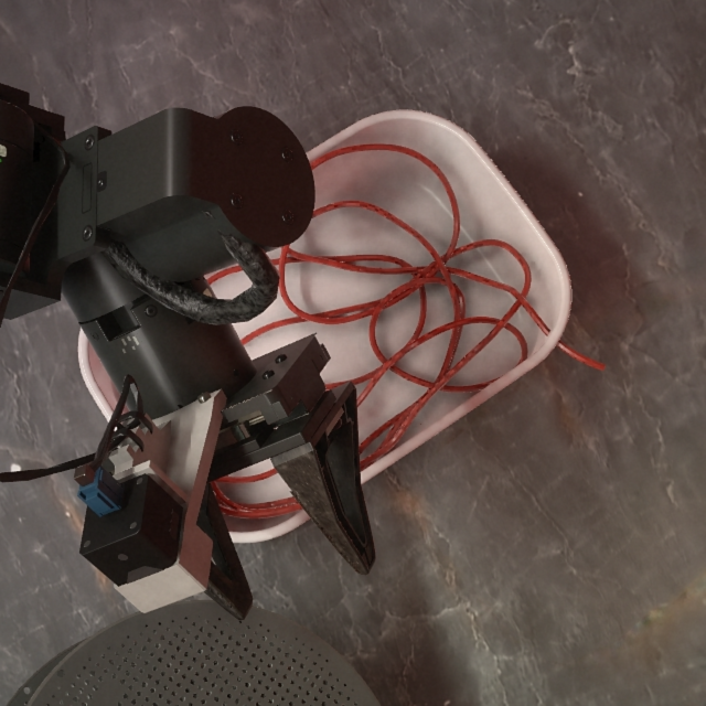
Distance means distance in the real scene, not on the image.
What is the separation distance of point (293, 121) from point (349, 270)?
0.096m

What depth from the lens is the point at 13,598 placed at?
36.30 inches

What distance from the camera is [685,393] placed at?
0.960 m

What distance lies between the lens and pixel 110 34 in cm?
101.3

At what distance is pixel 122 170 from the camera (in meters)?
0.670

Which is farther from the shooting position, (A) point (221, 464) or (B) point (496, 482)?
(B) point (496, 482)

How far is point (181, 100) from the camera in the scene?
1003 mm

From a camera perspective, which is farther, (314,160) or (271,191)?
(314,160)

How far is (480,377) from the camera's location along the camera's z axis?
0.958m

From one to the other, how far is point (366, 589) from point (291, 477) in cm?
21.4

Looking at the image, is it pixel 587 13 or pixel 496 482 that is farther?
pixel 587 13

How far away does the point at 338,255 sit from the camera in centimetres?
97.6

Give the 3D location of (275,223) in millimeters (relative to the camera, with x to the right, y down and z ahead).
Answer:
(-30, -50, 677)

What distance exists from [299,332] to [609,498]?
0.629ft

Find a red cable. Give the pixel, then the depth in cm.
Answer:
(398, 293), 95.8 cm

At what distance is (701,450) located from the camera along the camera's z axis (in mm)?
951

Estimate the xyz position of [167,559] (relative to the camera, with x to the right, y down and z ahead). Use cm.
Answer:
(-7.1, 7.9, 66.8)

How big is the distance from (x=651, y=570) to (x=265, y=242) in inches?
14.26
